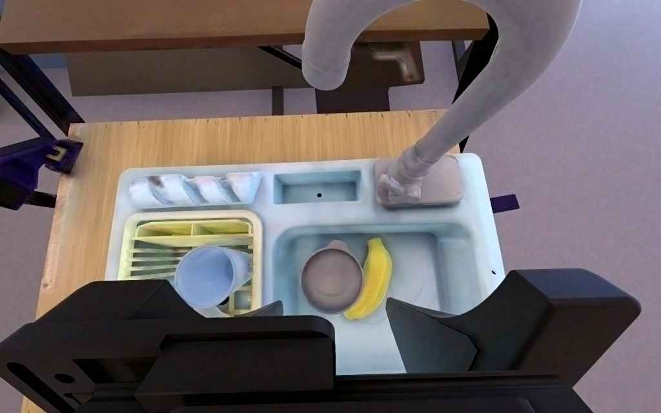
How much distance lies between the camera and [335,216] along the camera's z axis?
0.218 m

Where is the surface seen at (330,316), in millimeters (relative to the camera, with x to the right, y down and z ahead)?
(0, 132, 256)

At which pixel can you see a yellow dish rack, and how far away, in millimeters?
(216, 235), 207 millimeters

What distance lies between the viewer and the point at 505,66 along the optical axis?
7.7 centimetres

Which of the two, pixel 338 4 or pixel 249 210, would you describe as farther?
pixel 249 210

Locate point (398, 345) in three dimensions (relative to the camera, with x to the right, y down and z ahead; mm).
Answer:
(41, 85, 130)

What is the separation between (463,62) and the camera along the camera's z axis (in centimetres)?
114.1

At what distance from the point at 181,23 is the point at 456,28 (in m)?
0.340

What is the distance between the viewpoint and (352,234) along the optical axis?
0.271 m

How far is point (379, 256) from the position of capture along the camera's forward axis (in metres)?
0.244

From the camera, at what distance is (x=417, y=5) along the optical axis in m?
0.270

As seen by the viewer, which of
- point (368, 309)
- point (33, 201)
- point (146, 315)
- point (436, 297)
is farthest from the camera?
point (33, 201)

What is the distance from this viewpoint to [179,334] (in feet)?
0.123

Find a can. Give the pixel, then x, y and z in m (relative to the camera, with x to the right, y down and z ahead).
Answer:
[340, 272], at (0.010, 0.068, 0.218)

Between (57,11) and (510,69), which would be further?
(57,11)

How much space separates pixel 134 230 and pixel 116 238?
0.021m

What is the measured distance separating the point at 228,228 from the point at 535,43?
0.815 ft

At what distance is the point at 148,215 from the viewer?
0.210 meters

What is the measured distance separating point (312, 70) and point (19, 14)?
0.454 metres
